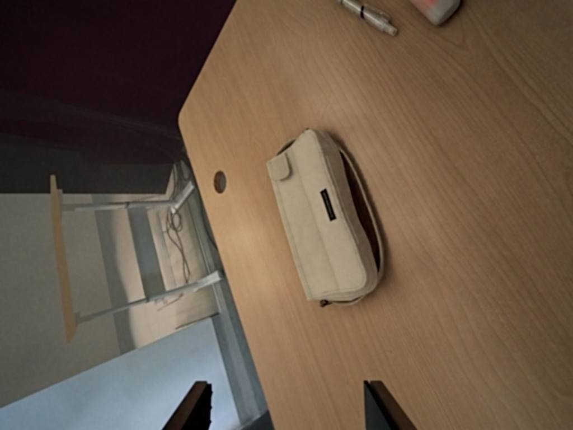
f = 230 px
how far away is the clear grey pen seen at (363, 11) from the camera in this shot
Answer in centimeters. roughly 26.2 cm
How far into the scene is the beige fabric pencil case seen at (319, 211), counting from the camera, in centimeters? roughly 28.3 cm
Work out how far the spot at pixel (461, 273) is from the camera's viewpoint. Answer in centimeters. roughly 22.6 cm
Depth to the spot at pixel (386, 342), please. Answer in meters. roughly 0.280 m
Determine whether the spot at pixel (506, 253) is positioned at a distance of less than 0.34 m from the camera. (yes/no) yes
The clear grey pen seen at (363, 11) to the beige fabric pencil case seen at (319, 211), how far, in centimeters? roughly 23.5 cm
